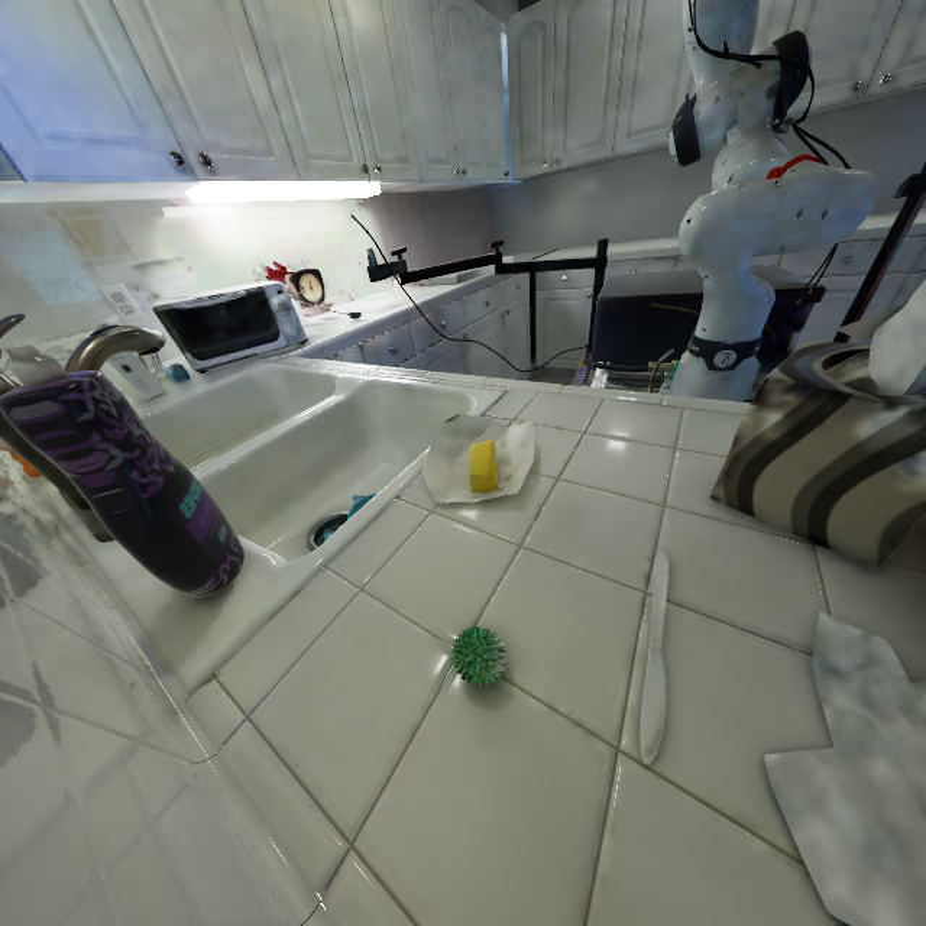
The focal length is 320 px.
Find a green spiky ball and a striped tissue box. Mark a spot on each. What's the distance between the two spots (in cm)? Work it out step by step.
Green spiky ball: at (475, 661), depth: about 20.9 cm
Striped tissue box: at (863, 442), depth: about 22.2 cm
Difference in the image plane: about 30.7 cm
Depth difference = 22.2 - 20.9 = 1.3 cm
Distance = sqrt(difference in the image plane^2 + depth difference^2) = sqrt(30.7^2 + 1.3^2) = 30.7 cm
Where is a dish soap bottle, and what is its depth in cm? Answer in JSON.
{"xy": [181, 537], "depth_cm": 27.1}
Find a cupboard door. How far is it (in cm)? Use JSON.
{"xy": [394, 159], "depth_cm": 155.7}
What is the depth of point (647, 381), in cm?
90.2
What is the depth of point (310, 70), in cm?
117.7
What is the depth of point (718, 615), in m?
0.240
